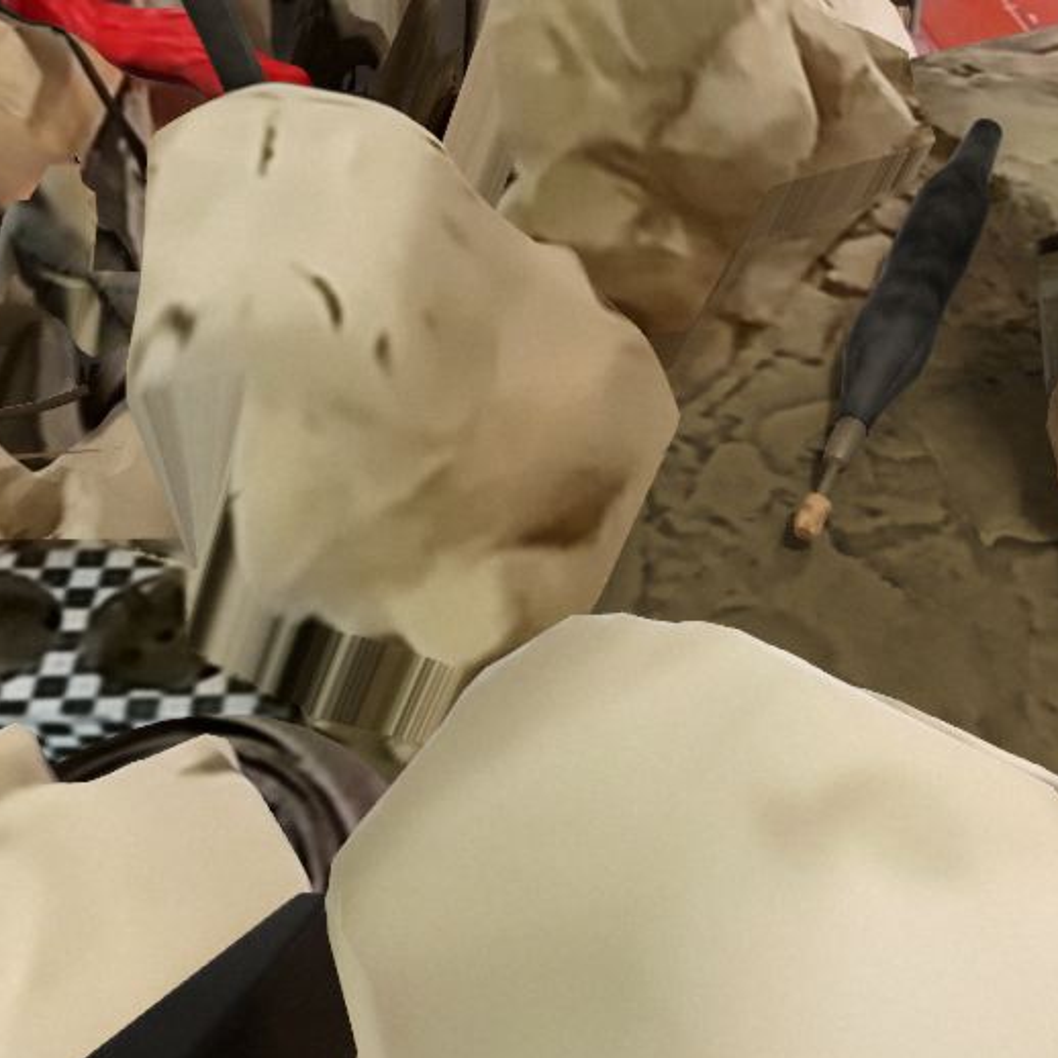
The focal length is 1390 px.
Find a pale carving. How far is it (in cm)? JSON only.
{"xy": [356, 289], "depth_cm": 26.6}
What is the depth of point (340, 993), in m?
0.111
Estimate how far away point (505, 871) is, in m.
0.077
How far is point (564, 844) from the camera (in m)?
0.076
